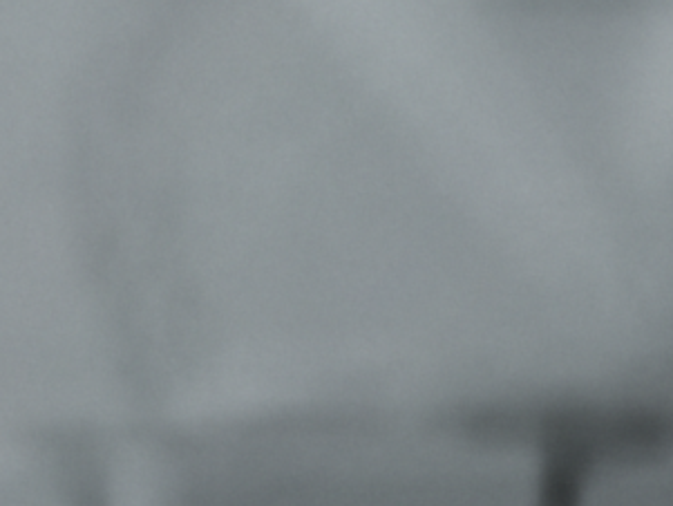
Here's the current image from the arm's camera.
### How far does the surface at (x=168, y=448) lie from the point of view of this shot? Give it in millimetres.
129 mm

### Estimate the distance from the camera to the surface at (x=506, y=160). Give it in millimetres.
114 mm

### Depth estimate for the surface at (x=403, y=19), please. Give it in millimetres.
107 mm

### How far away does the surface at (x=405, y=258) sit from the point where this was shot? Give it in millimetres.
119 mm

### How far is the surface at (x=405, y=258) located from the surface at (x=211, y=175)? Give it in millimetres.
30 mm

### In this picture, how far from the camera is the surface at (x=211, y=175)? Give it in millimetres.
113 mm

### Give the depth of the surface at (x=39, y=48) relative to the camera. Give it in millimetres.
106 mm

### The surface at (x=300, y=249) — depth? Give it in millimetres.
118 mm

